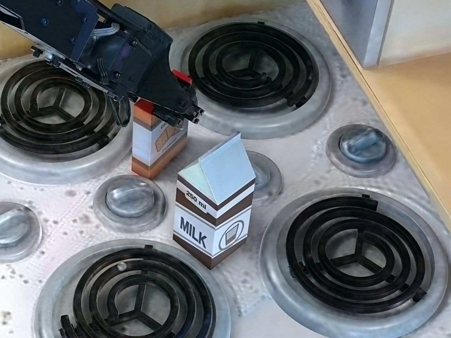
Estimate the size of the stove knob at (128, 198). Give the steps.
Physical size ≈ 3.5 cm
Edge pixels: (106, 198), (154, 198)
Size in the image = 154 - 106 = 48 px
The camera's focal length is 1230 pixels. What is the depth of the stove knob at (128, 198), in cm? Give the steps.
Depth = focal length * physical size / size in the image = 1230 * 3.5 / 48 = 89.7 cm
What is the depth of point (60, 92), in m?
0.975
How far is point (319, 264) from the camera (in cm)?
87.6
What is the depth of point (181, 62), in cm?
100.9
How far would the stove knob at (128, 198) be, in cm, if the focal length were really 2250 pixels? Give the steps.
Depth = focal length * physical size / size in the image = 2250 * 3.5 / 48 = 164.1 cm
